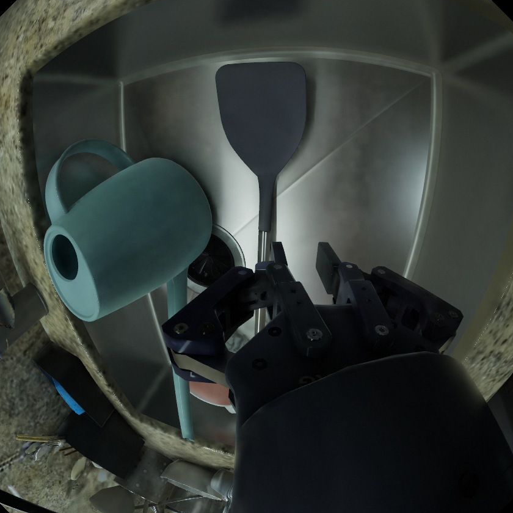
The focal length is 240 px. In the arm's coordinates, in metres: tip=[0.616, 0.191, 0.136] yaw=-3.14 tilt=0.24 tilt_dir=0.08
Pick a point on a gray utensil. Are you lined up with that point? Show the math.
Gray utensil: pixel (262, 104)
Going straight down, the gripper lands at: (305, 213)
Gap right in the image ≈ -0.046 m
Gap up in the image ≈ 0.116 m
Image right, in the arm's axes = (cos(yaw), sin(yaw)) = (cos(-3.14), sin(-3.14)) = (-1.000, -0.002)
Image up, in the arm's axes = (-sin(yaw), cos(yaw)) = (0.002, -1.000)
Move = gap right × image right + gap up × image up = -0.046 × (-1.000, -0.002) + 0.116 × (0.002, -1.000) = (0.046, -0.116) m
Target = tip + move = (0.616, 0.191) + (0.046, -0.116) = (0.662, 0.075) m
Distance to move = √(0.046² + (-0.116)²) = 0.125 m
Lined up (within 0.02 m)? 0.125 ≥ 0.02, so no
